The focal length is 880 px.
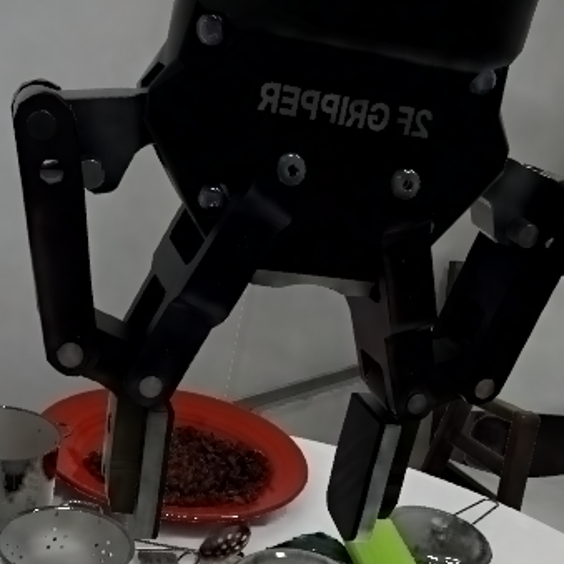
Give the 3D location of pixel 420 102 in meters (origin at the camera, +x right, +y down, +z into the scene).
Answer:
(0.030, -0.038, 0.198)

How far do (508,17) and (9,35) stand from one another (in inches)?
32.07

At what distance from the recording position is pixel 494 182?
0.216 metres

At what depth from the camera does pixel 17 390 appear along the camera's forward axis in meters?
1.041

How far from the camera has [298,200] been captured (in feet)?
0.617

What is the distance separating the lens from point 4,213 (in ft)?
3.139

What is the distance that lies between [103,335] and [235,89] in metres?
0.060

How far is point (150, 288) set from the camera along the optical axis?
21.3 cm

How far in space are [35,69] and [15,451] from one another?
1.354 ft

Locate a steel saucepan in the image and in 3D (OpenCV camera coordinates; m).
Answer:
(7, 465), at (-0.204, 0.136, 0.641)

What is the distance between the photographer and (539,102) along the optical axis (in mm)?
1941

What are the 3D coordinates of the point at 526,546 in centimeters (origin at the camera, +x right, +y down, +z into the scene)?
(23.1, 25.0, 80.8)

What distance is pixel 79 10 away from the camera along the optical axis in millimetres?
960

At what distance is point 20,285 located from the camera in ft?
3.283
